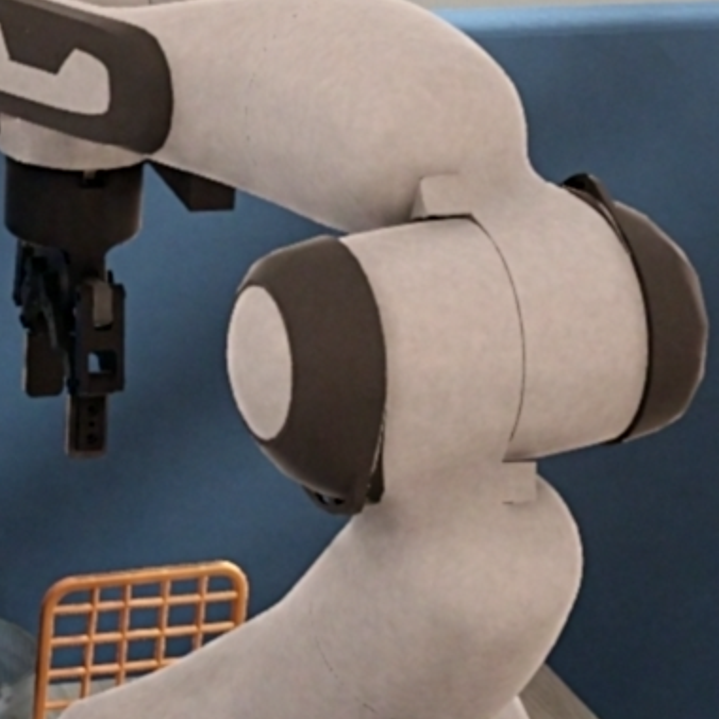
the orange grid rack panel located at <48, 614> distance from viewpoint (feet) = 8.5
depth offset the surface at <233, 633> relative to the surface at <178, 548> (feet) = -3.0
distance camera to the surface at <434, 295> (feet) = 6.5
